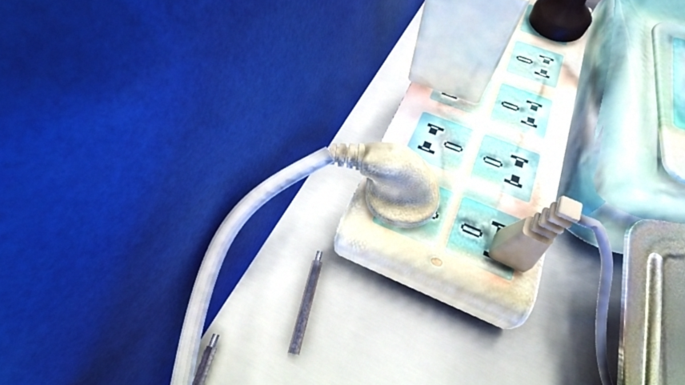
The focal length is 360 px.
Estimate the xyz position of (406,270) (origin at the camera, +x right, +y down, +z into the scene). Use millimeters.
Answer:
(30, 36, 164)

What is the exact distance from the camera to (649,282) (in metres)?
0.14

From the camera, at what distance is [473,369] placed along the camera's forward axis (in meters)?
0.17

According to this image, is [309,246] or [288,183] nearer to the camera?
[288,183]

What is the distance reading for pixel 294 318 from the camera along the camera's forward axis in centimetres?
18.1

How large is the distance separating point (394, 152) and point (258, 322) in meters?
0.11

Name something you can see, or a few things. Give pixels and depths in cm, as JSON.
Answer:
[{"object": "cable", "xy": [599, 326], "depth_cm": 14.3}, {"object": "socket strip", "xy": [479, 141], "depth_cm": 18.7}, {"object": "metal spacer", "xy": [304, 306], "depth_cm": 17.8}]

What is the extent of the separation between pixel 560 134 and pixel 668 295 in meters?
0.09

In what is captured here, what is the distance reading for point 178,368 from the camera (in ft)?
0.44

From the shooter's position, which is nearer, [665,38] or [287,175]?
[287,175]

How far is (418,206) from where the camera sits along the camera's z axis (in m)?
0.16

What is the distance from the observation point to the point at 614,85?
18.5 cm

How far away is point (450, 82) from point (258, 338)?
0.17 metres

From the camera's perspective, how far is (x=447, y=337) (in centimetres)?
17.5

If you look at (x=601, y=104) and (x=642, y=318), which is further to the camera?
(x=601, y=104)

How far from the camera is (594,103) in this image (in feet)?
0.62

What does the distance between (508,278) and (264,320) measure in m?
0.12

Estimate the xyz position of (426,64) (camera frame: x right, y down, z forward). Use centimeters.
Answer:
(4.6, -7.0, 18.9)
